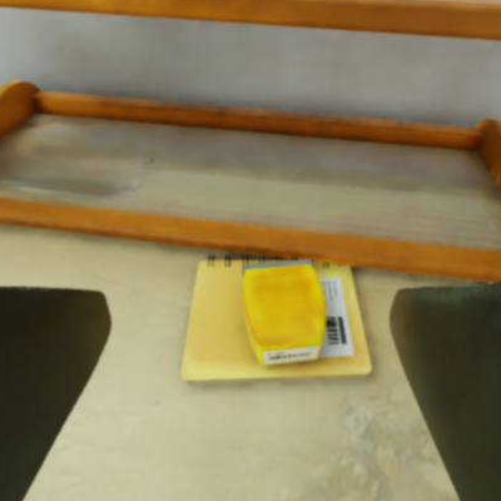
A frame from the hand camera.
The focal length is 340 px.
Operator: open gripper how much for the small yellow box (centimetres)? No need to be exact. Digits only.
Robot: 4
Operator: In this picture, how far from the camera is the wooden rack (centimetres)? No need to be exact. Digits only.
Robot: 30
